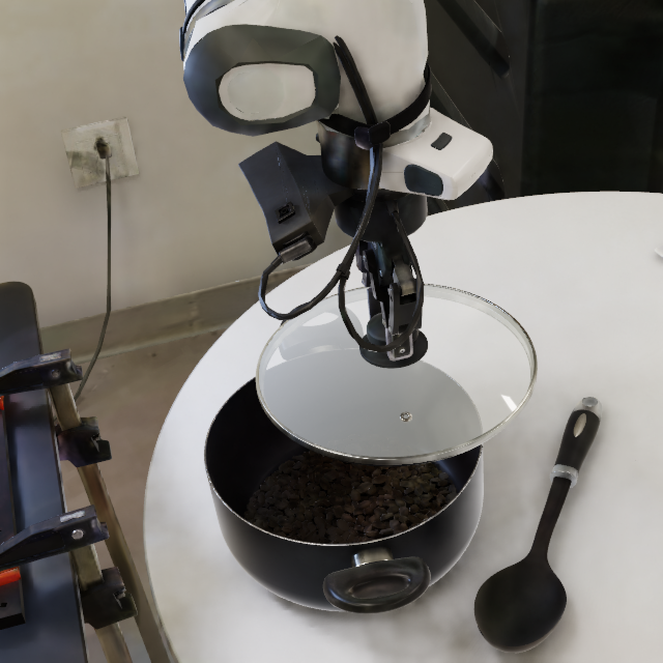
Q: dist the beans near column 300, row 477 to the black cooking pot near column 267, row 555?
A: Around 163 millimetres.
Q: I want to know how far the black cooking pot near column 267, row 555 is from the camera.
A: Looks like 1039 millimetres.
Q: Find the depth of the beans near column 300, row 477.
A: Around 1193 millimetres.
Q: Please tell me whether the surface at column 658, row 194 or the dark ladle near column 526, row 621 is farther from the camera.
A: That's the surface at column 658, row 194.
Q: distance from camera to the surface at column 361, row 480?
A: Roughly 1191 millimetres.
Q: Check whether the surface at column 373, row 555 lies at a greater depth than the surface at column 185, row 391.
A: No
